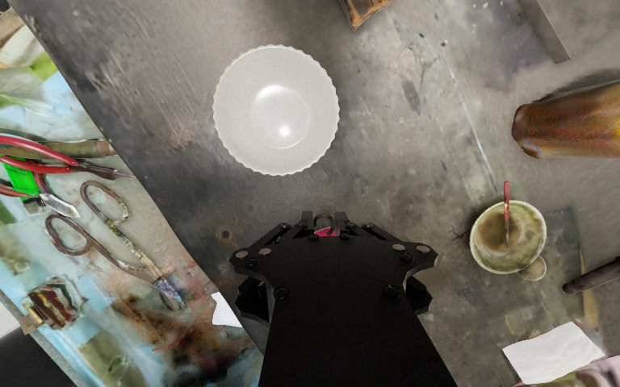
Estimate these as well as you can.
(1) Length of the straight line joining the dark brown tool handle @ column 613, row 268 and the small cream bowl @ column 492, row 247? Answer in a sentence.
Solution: I'd say 12.9 centimeters.
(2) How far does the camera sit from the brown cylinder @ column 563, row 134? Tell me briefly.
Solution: Around 17.4 centimeters.
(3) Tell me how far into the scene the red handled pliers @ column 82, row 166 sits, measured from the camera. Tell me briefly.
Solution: Close to 27.0 centimeters.
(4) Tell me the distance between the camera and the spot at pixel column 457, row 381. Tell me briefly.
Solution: About 25.2 centimeters from the camera.
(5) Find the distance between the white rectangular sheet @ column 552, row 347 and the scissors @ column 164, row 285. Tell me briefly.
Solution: About 46.5 centimeters.
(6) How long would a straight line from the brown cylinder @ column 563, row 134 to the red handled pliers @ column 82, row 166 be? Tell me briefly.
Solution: Best guess: 47.3 centimeters.
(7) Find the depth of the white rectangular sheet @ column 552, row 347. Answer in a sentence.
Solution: It's 24.3 centimeters away.
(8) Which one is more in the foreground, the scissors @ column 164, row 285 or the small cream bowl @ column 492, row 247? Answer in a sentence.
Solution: Pretty sure it's the small cream bowl.
